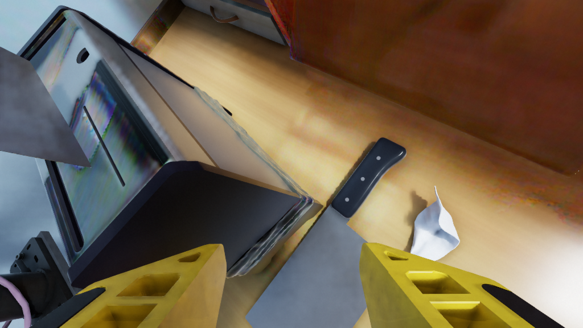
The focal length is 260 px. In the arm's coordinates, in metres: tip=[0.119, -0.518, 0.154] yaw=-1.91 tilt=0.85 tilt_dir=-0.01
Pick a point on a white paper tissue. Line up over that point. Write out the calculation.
White paper tissue: at (440, 234)
Going straight down, the gripper lands at: (358, 248)
Error right in the picture ≈ 0.079 m
Error up in the picture ≈ 0.012 m
Picture right, in the arm's axes = (cos(yaw), sin(yaw)) = (cos(-1.91), sin(-1.91)) = (-0.333, -0.943)
Picture up, in the arm's axes = (-sin(yaw), cos(yaw)) = (0.943, -0.333)
Move = error right * picture right + error up * picture up = 0.079 * (-0.333, -0.943) + 0.012 * (0.943, -0.333) = (-0.015, -0.078) m
New position = tip + move = (0.119, -0.518) + (-0.015, -0.078) = (0.104, -0.596) m
Distance to move = sqrt((-0.015)^2 + (-0.078)^2) = 0.079 m
Lined up before moving (within 0.02 m)? 0.079 >= 0.02, so no
